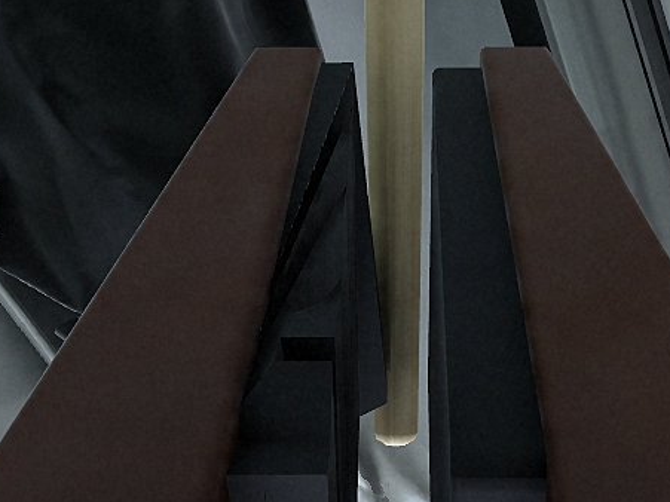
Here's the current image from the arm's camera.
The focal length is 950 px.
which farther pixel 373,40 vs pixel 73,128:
Pixel 73,128
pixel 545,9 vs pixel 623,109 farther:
Pixel 623,109
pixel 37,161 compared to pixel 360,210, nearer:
Pixel 360,210
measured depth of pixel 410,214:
72 mm
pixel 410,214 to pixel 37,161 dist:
389 mm
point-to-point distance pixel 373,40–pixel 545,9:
865 mm
